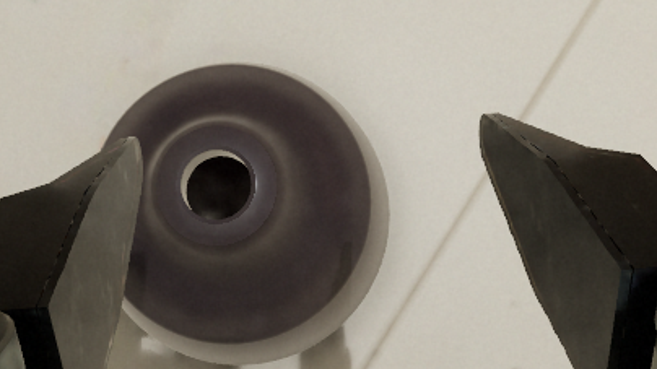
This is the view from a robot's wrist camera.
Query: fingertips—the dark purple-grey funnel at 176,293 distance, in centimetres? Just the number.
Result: 11.3
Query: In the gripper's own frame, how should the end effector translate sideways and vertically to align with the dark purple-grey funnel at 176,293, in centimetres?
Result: left: 3.5, then down: 8.1
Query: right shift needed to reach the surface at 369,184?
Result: Yes.
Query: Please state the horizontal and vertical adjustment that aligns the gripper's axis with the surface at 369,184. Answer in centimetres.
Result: right: 2.5, then down: 5.9
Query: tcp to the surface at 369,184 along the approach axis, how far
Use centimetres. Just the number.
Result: 9.8
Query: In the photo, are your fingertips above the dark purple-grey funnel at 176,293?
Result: Yes.
